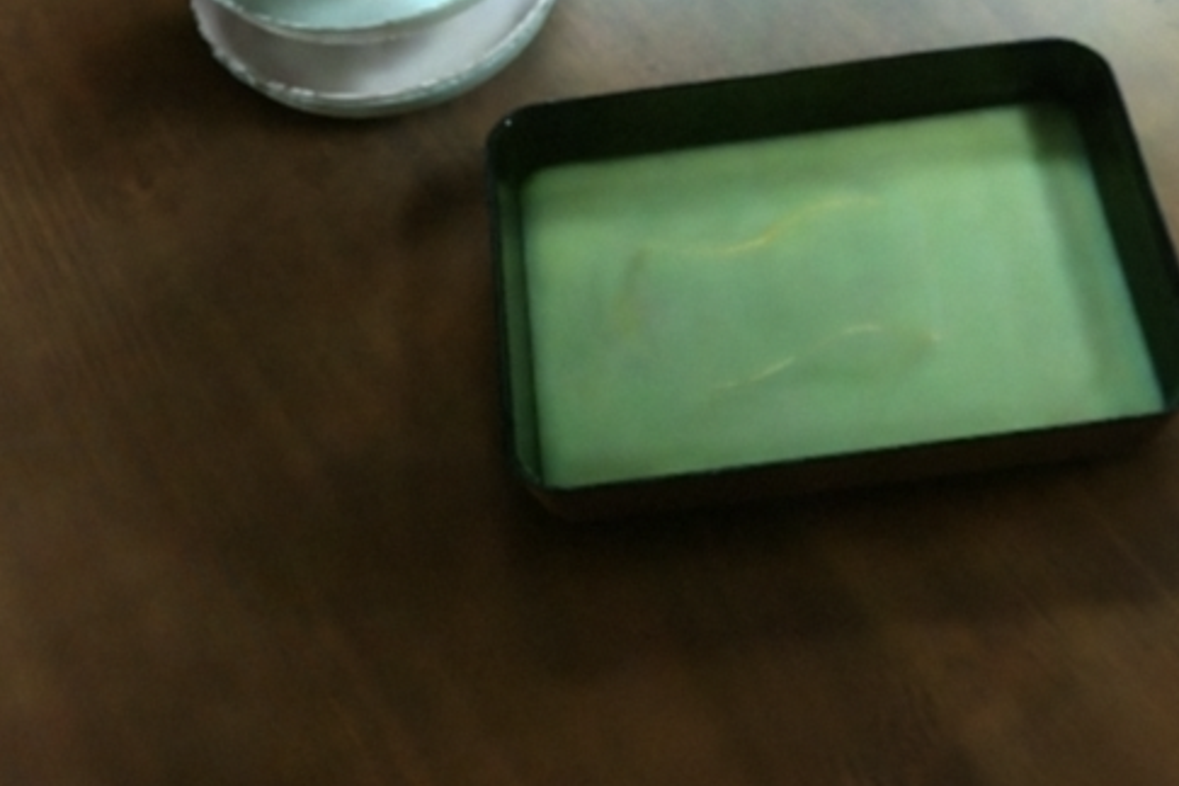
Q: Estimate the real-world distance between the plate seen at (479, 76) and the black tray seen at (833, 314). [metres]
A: approx. 0.201 metres
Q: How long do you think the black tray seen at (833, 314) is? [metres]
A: approx. 0.272 metres
